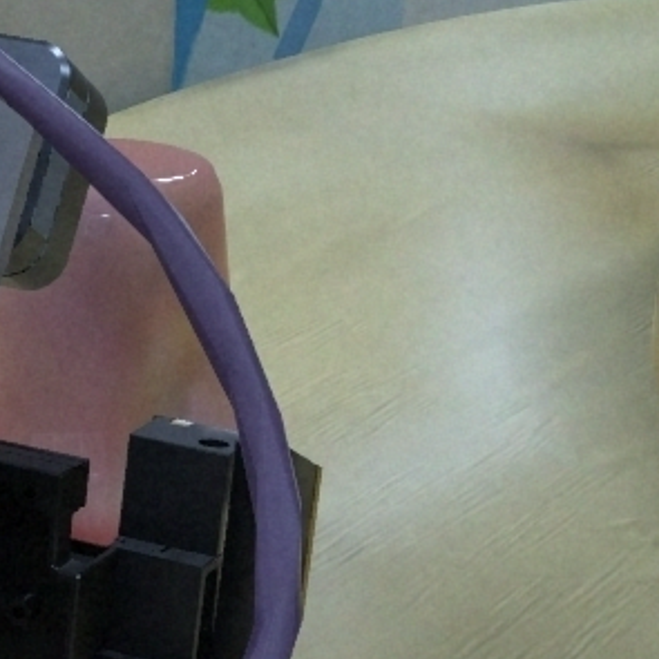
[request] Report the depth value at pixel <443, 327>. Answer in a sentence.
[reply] In this image, the depth of pixel <443, 327> is roughly 26.7 in.
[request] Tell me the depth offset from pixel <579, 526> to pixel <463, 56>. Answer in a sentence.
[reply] Taking pixel <579, 526> as the reference, pixel <463, 56> is farther away by 17.1 in.
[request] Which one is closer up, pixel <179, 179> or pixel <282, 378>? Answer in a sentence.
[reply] When pixel <179, 179> and pixel <282, 378> are compared by distance to the camera, the closer is pixel <179, 179>.
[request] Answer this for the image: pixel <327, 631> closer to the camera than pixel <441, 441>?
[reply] yep
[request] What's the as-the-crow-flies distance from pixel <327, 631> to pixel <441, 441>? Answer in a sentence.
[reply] The actual distance between pixel <327, 631> and pixel <441, 441> is close to 4.4 in.
